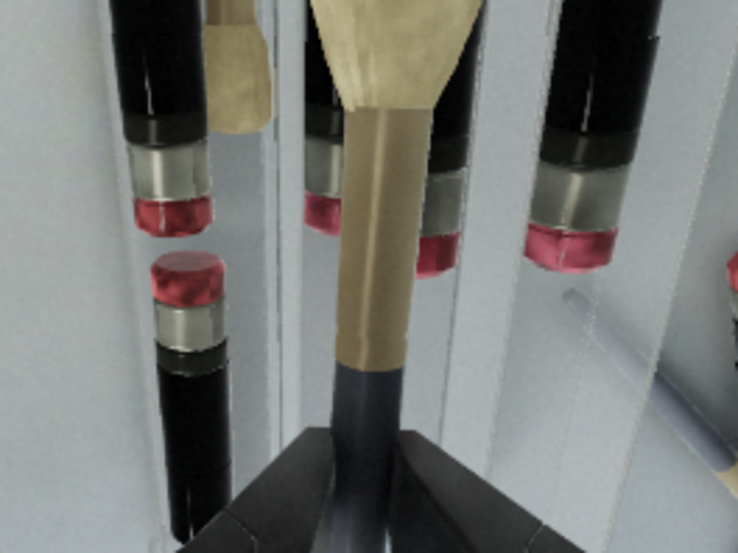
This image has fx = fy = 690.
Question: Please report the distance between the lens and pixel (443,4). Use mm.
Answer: Somewhere near 81 millimetres.

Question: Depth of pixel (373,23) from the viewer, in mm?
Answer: About 79 millimetres from the camera.

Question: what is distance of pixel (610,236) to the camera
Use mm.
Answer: The camera is 133 millimetres from pixel (610,236).

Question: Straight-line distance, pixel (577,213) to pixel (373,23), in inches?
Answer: approx 2.5 inches

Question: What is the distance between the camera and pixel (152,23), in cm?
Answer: Depth: 13.2 centimetres.

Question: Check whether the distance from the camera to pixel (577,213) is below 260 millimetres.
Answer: Yes

